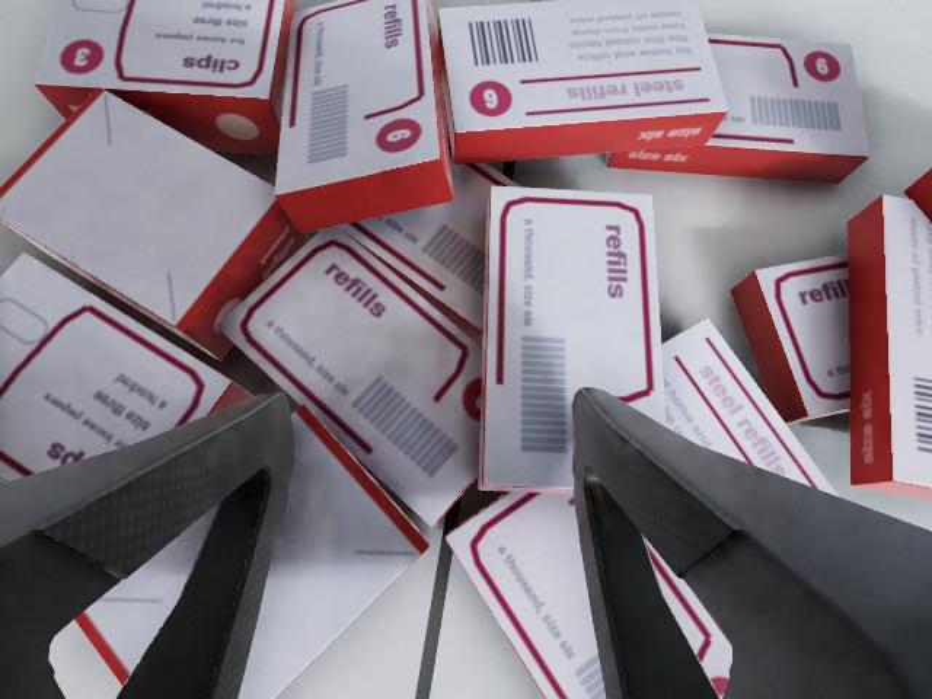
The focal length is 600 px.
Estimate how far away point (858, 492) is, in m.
0.142
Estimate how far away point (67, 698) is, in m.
0.123
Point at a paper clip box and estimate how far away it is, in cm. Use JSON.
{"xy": [130, 208], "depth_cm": 13.1}
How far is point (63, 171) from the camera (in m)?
0.133
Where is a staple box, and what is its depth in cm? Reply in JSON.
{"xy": [787, 307], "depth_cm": 14.1}
